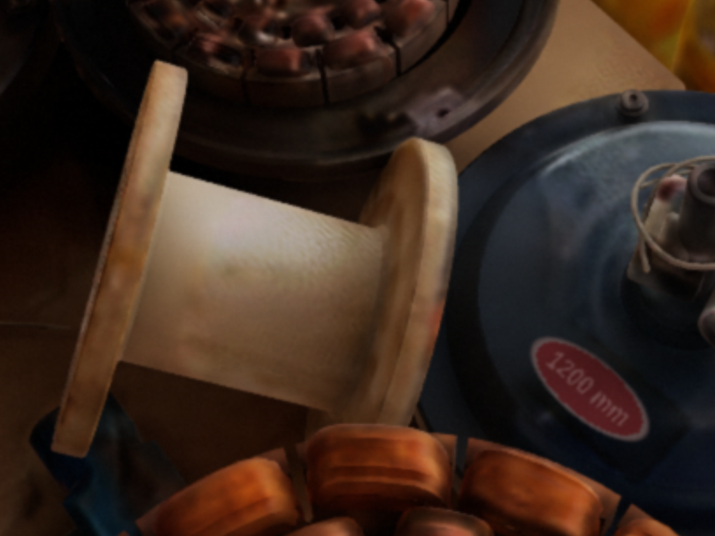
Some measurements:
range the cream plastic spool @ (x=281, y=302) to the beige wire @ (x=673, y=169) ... 0.123 m
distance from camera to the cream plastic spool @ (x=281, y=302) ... 0.425 m
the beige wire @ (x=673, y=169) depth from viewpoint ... 0.426 m
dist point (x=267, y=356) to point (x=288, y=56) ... 0.112 m
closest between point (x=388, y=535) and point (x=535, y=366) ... Point (x=388, y=535)
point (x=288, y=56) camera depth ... 0.484 m
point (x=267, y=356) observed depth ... 0.429 m
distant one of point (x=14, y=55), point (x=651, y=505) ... Point (x=14, y=55)
